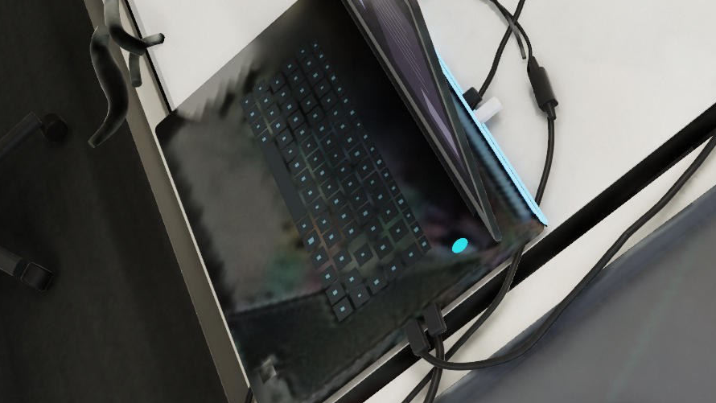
In the actual world, the black cable located at (549,325) is how far from the black laptop located at (322,122)? Around 33.1 cm
Measure how far point (667,183) and point (335,296) are from each other. Around 29.4 cm
What distance is point (216,204) from the camera at? Around 116.1 cm
So how far away from us is point (389,190) in this picture? Around 104.1 cm
At what distance from the camera does the black laptop located at (322,122) appear? Around 112.3 cm
Distance of the black cable located at (549,325) from the lens? Around 90.0 cm
Between point (277,100) and point (414,376), which is further from where the shot was taken? Point (277,100)
Tell me how far into the scene point (335,296) sits, measured from the camera. Around 102.6 cm
